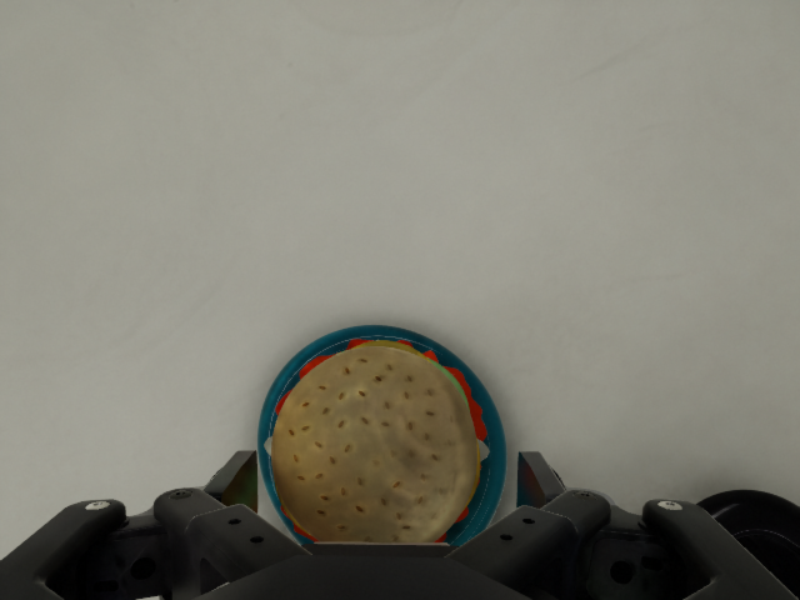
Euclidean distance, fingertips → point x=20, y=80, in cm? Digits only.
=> 24.7
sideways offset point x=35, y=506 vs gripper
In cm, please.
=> left: 14.4
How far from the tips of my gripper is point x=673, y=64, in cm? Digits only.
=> 22.9
